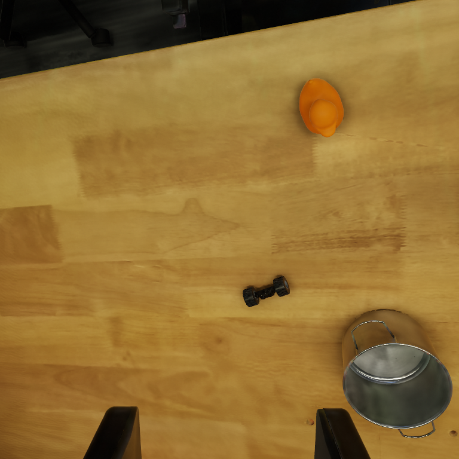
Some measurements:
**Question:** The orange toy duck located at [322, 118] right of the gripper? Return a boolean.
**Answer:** True

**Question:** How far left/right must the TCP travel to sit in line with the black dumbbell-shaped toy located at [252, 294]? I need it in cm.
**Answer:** Right 2.6 centimeters

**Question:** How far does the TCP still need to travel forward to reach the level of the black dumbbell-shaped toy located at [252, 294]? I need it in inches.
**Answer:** 12.0 inches

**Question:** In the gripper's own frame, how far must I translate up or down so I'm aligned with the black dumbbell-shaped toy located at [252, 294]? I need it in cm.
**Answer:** Down 8.0 centimeters

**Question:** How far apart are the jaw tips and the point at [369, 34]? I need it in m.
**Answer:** 0.347 meters

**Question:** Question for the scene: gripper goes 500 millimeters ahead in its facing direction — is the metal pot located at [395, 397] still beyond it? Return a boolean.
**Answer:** False

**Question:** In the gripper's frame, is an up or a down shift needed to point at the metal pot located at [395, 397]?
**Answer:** Down

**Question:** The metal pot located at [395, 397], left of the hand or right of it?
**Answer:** Right

